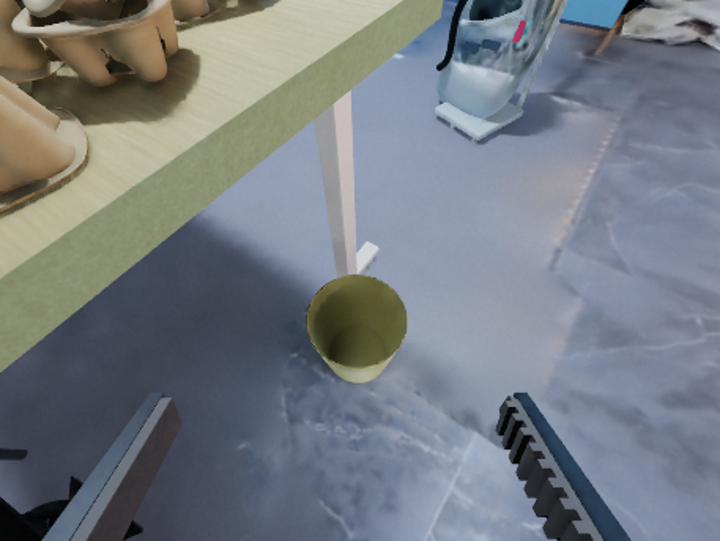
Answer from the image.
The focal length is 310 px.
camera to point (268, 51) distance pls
0.268 meters
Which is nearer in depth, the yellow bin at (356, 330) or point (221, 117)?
Point (221, 117)
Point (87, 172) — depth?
0.188 meters
